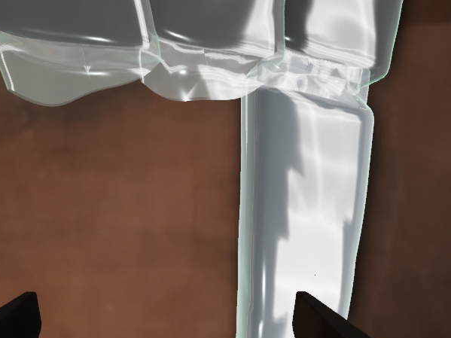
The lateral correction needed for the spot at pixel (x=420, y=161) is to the right.
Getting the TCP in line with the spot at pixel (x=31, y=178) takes six centimetres to the left and two centimetres up.
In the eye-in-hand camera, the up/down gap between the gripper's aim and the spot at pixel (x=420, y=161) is three centimetres up.
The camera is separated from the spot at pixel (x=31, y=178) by fourteen centimetres.
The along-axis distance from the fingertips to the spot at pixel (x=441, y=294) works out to two centimetres.
